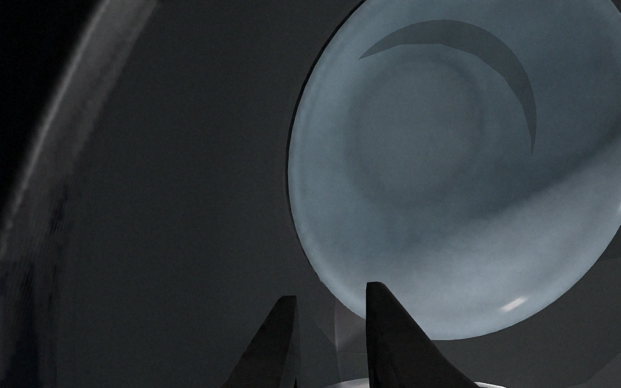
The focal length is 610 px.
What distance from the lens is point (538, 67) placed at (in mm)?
192

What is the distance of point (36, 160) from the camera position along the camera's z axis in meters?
0.104

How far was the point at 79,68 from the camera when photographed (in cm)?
10.5

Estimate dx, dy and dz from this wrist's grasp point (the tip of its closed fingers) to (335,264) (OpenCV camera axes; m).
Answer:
(0.003, -0.003, 0.055)

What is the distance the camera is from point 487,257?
20.1 centimetres

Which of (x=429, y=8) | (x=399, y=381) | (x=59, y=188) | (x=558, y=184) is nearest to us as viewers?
(x=399, y=381)

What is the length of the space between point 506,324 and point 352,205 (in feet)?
0.196

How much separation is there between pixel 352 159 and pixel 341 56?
5.0 cm

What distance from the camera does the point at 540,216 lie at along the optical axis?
0.201m

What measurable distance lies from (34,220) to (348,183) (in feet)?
0.337

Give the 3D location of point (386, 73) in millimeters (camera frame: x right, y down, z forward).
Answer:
(25, -39, 197)

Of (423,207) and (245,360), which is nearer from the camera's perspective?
(245,360)

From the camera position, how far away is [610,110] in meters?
0.183

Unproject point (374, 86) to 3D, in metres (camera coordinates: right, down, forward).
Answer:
(0.021, -0.035, 0.197)

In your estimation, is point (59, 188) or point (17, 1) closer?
point (17, 1)

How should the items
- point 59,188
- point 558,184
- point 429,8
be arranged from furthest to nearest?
point 558,184 > point 429,8 > point 59,188

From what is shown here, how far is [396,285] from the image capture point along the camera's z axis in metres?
0.188

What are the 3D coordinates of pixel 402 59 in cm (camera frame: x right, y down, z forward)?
(2.9, -4.3, 19.6)

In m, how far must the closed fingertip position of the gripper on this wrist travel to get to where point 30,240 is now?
0.065

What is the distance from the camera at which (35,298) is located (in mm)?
154

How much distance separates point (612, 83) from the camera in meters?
0.179

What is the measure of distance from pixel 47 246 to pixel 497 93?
14.6 cm

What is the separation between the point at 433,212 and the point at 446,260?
0.063 feet

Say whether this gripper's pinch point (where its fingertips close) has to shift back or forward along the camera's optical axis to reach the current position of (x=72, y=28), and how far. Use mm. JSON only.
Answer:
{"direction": "back", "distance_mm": 21}

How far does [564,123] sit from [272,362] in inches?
5.81

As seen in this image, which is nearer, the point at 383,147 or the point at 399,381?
the point at 399,381

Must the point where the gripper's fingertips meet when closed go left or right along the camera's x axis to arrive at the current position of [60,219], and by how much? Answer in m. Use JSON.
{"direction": "left", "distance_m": 0.069}
